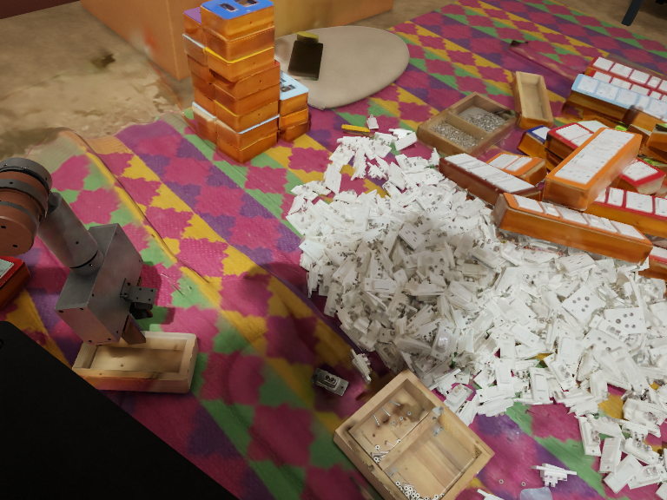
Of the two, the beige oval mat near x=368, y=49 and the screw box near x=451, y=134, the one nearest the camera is the screw box.
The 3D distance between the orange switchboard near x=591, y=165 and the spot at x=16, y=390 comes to 93 cm.
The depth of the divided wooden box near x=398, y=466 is 70 cm.
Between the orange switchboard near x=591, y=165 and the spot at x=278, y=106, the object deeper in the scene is the spot at x=278, y=106.
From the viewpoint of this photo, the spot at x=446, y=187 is 107 cm away.
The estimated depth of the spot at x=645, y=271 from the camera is 94 cm.
